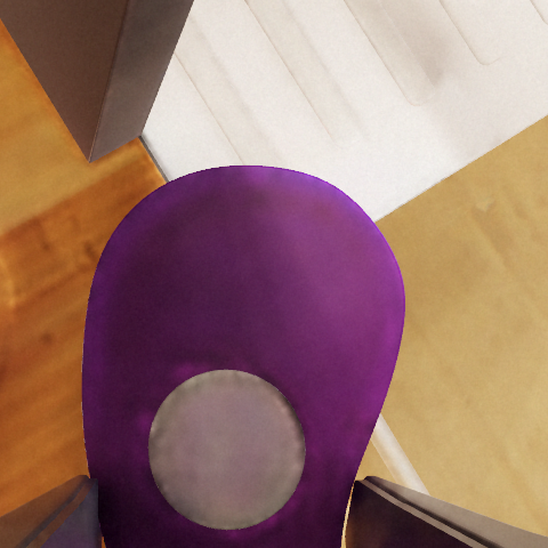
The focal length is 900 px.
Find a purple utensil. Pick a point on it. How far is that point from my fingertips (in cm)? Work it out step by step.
Where the fingertips would meet: pixel (216, 504), depth ≈ 11.1 cm
Purple utensil: pixel (204, 297), depth ≈ 11.3 cm
Forward = object depth - fingertip depth = 11.3 - 11.1 = 0.2 cm
Right of the fingertips ≈ -0.1 cm
Down from the fingertips ≈ -2.5 cm
Distance = √(forward² + right² + down²) = √(0.2² + (-0.1)² + (-2.5)²) = 2.5 cm
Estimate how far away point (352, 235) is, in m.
0.114
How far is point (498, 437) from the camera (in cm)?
27.8
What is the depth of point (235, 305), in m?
0.112
